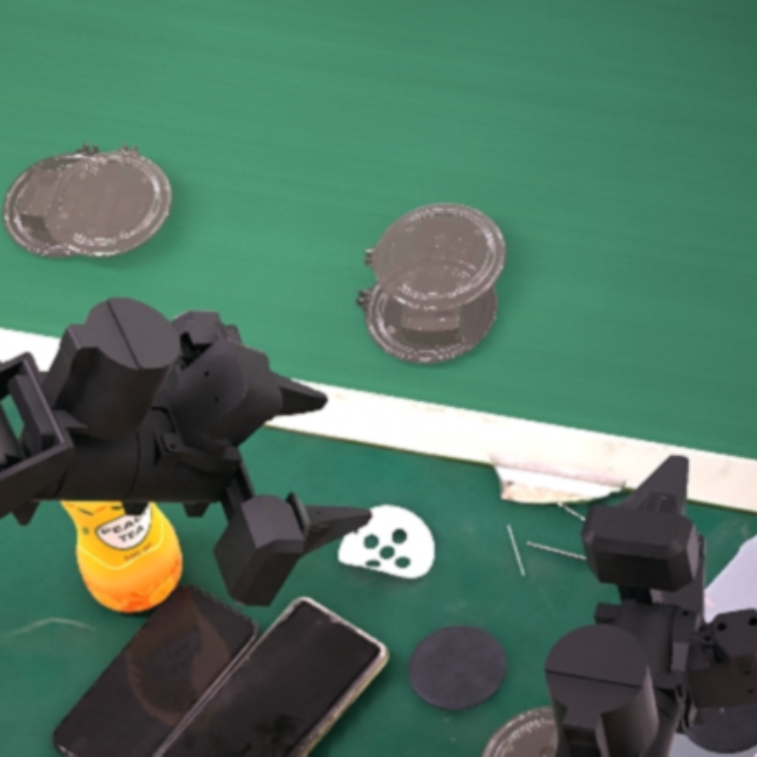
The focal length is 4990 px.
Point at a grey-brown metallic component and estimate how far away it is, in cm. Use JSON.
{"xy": [84, 202], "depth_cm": 348.5}
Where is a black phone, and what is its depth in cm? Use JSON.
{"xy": [293, 700], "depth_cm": 322.1}
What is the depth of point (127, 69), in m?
3.585
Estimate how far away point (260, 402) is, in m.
2.901
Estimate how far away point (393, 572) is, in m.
3.272
